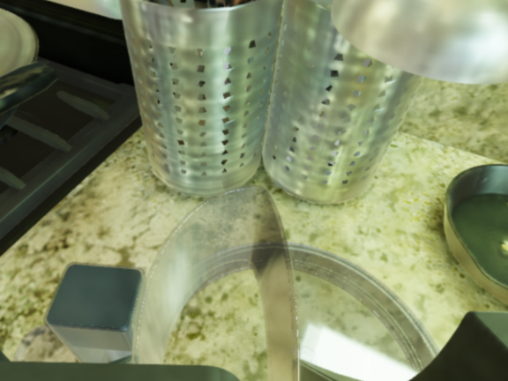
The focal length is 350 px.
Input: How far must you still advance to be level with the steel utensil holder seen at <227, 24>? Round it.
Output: 13 centimetres
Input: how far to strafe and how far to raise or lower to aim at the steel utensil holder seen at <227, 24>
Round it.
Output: right by 1 centimetre / up by 14 centimetres
